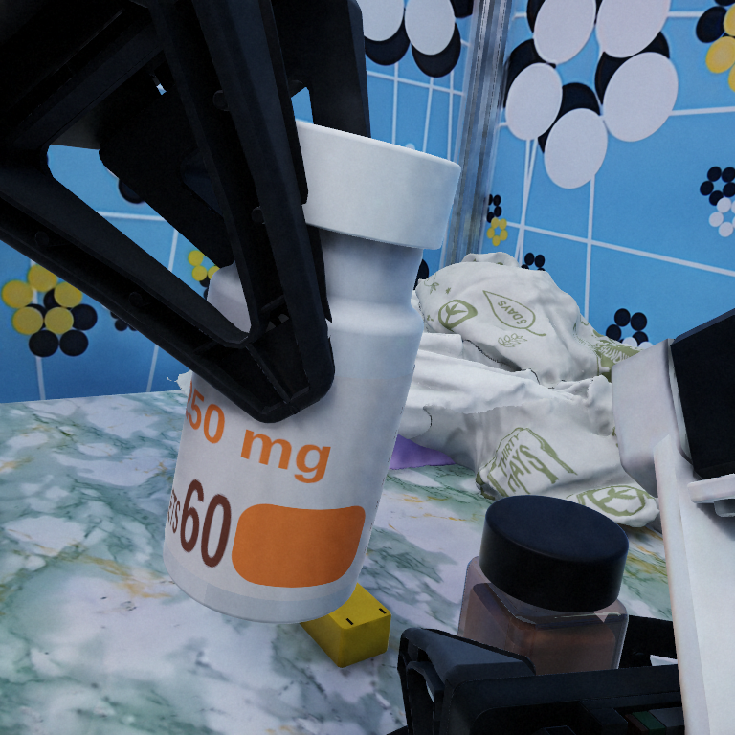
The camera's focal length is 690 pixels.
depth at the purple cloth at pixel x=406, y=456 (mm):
583
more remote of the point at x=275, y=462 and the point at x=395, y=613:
point at x=395, y=613
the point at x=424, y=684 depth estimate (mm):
203
